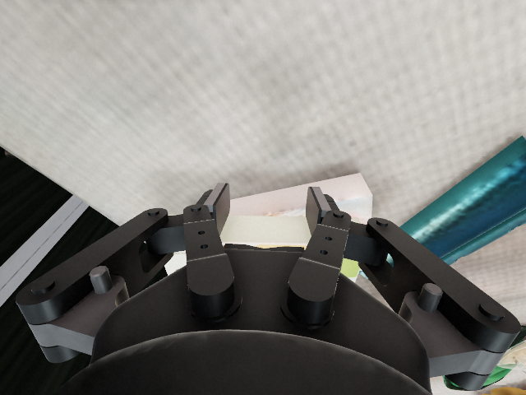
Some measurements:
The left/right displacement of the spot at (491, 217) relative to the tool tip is 0.179 meters right.
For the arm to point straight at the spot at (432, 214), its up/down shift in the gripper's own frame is 0.032 meters down.
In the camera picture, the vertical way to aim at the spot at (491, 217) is down.
